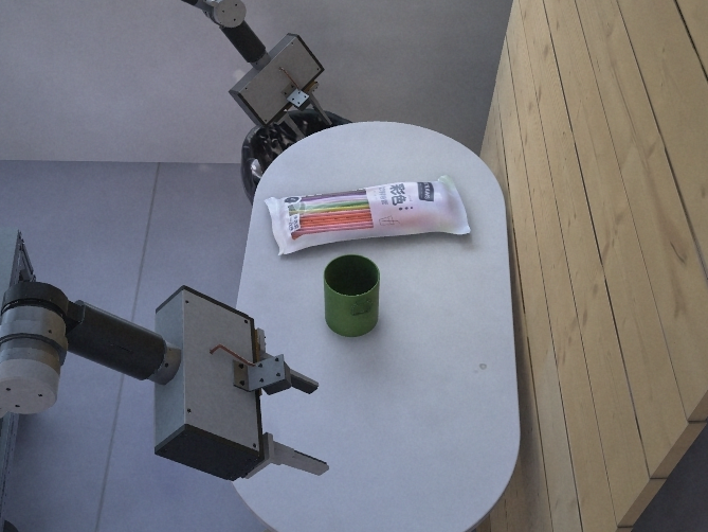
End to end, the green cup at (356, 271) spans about 0.12 meters.
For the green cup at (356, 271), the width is 0.07 meters.
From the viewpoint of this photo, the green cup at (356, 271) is 1.48 meters away.
